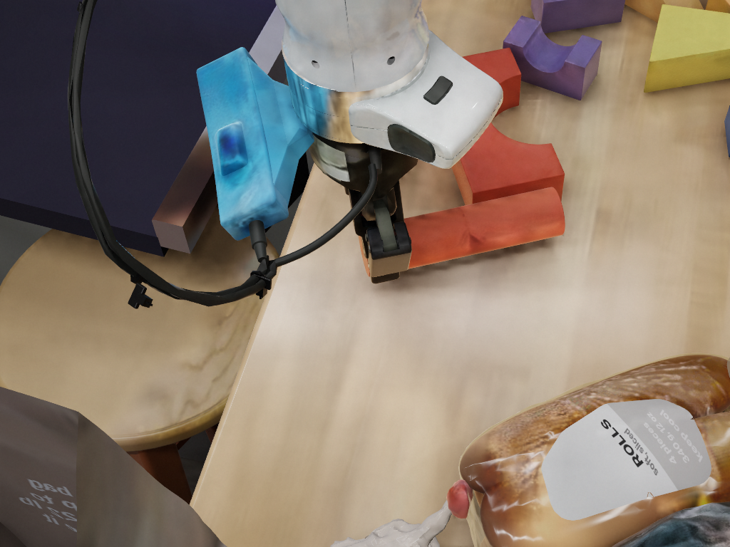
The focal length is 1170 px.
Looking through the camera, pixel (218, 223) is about 1.339 m away.
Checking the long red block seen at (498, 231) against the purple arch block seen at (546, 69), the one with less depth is the long red block.
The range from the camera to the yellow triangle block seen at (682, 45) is 0.978 m.
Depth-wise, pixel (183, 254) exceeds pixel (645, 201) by 0.387 m.
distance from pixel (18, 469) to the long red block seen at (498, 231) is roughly 0.417 m
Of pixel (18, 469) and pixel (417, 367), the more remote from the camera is pixel (417, 367).
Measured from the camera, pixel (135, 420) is 1.187 m away.
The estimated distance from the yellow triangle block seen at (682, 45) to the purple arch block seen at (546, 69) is 0.114 m.
